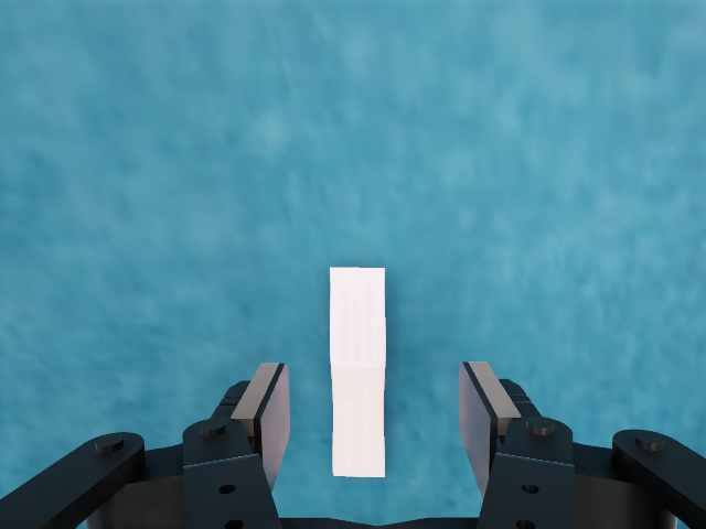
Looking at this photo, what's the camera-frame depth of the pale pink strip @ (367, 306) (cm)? 18.1 cm
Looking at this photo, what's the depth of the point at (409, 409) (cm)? 19.5 cm
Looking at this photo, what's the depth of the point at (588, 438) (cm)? 19.7 cm
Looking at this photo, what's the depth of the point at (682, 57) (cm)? 16.6 cm
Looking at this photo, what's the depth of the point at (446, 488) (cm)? 20.3 cm
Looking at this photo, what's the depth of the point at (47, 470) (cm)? 10.0 cm
